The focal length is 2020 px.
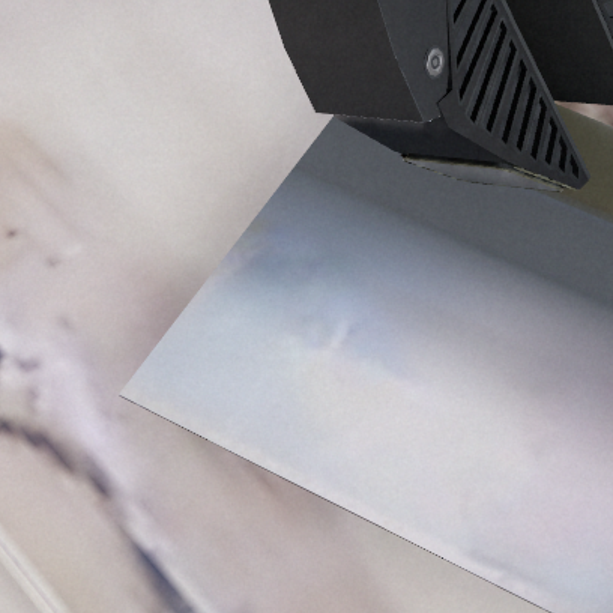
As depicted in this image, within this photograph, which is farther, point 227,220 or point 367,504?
point 227,220

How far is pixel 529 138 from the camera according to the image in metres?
0.359

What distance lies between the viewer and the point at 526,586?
1.114 feet

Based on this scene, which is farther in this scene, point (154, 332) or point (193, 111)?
point (193, 111)

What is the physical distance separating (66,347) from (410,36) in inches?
4.06

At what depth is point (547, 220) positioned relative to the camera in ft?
1.255

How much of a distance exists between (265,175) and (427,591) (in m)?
0.100

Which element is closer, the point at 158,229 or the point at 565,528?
the point at 565,528

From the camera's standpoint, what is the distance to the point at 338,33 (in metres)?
0.334

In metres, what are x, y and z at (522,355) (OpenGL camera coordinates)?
(0.039, -0.009, -0.366)

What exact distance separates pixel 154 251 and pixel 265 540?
0.230ft

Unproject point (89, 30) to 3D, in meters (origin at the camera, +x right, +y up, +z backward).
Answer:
(-0.047, 0.060, -0.441)

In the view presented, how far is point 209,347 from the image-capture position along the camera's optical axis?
0.373m

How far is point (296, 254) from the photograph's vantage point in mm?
383

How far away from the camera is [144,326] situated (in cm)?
39.5

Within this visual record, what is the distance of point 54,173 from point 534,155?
0.109 metres

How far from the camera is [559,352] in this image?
0.365 meters

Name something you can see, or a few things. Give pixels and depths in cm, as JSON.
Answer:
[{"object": "metal scraper", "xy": [564, 471], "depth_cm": 35.2}]
